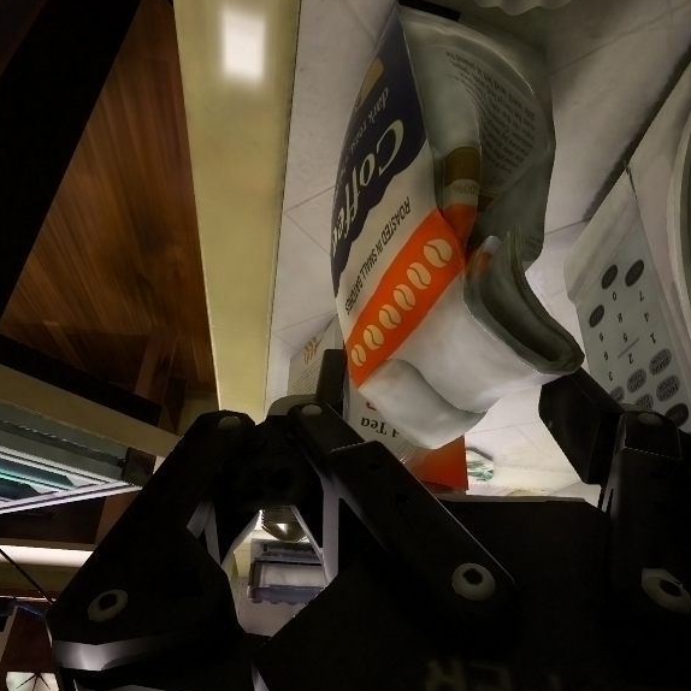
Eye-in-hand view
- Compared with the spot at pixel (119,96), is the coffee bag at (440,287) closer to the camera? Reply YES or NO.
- YES
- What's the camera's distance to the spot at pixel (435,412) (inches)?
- 7.5 inches
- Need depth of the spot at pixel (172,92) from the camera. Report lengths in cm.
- 125.5 centimetres
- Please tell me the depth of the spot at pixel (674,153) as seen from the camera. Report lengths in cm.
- 21.0 centimetres
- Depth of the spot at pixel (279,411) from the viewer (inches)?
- 5.1 inches
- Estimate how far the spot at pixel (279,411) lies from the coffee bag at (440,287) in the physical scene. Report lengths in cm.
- 6.7 centimetres
